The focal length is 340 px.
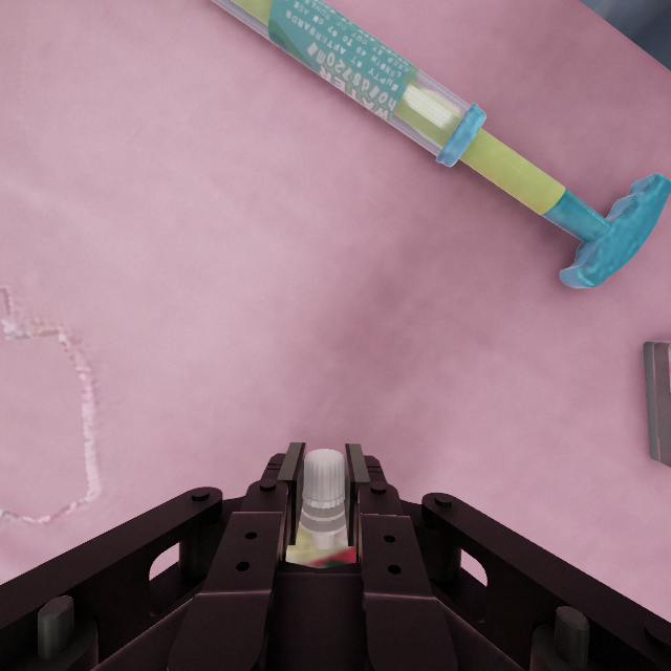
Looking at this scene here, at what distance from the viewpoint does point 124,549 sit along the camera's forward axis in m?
0.075

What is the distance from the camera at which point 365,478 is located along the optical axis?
114 millimetres

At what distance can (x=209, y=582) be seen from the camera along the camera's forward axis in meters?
0.060

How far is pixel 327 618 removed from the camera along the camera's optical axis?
6.1 centimetres

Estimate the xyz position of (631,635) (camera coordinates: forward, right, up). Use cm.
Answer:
(5.8, 5.0, -5.1)

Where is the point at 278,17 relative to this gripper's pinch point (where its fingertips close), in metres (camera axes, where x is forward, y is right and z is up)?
(0.034, -0.025, 0.221)

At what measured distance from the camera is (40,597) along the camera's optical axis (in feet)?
0.203

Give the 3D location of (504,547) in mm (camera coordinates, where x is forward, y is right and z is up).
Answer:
(79, 40, -50)

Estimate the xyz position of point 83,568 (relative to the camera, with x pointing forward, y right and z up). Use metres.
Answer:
(0.069, -0.051, -0.047)

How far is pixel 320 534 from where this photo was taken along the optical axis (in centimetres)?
12.8

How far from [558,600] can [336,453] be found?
0.274 ft

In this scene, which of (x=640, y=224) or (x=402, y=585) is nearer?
(x=402, y=585)

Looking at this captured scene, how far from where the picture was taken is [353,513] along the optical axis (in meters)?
0.112

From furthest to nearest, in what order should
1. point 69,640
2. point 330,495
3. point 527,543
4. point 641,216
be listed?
point 641,216 → point 330,495 → point 527,543 → point 69,640

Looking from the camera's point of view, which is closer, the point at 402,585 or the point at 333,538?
the point at 402,585

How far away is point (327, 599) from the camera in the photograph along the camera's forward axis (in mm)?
65

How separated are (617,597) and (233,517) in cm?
8.0

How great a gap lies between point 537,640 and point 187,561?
0.083 m

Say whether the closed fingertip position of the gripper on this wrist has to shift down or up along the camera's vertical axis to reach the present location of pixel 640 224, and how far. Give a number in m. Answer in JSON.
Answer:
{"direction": "up", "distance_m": 0.119}

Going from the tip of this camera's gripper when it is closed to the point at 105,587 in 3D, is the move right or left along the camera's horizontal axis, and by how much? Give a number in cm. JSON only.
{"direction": "left", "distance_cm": 4.2}

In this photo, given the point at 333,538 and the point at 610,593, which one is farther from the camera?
the point at 333,538

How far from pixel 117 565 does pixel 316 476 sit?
0.069 meters

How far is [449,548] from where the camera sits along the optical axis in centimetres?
9.3

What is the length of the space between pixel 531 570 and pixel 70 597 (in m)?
0.091

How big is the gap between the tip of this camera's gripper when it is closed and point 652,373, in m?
0.219

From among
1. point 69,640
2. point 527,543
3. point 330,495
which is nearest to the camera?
point 69,640

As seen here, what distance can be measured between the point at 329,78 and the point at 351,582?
0.227 metres
